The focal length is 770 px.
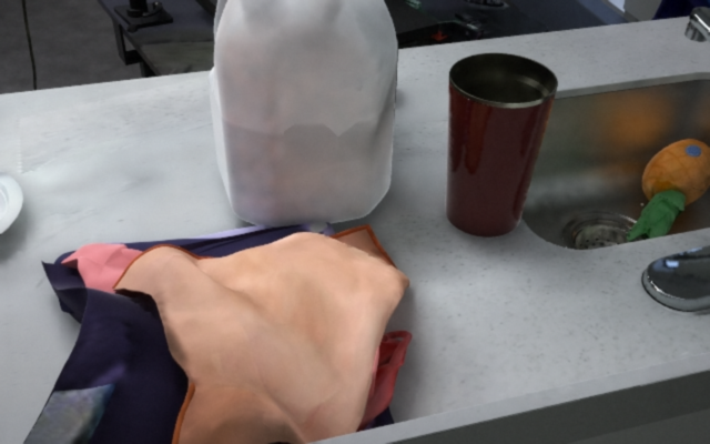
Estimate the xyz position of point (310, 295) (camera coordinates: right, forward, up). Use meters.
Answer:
(-0.030, 0.512, -0.049)

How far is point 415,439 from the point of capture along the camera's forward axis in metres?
0.393

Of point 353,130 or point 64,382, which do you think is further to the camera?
point 353,130

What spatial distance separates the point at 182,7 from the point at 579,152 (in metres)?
0.704

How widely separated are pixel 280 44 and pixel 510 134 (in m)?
0.194

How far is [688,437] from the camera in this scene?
0.425m

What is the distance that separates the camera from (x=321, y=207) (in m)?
0.667

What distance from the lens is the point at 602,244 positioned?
0.961 meters

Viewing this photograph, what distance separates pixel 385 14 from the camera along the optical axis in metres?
0.611

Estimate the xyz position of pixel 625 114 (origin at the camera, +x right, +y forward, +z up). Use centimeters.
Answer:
(33.8, 95.7, 13.4)

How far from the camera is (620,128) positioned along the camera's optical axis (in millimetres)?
969

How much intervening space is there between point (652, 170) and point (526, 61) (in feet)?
1.236

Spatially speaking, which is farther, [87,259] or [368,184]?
[368,184]

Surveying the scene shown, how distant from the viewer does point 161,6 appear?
1.227 m

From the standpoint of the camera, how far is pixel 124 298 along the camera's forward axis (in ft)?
1.731

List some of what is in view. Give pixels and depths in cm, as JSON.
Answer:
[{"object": "orange cloth", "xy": [300, 354], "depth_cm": 48.6}, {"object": "white translucent plastic jug", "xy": [267, 98], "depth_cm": 59.0}, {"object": "dark red tumbler", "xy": [492, 171], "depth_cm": 63.3}]

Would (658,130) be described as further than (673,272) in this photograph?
Yes

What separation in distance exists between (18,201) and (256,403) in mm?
382
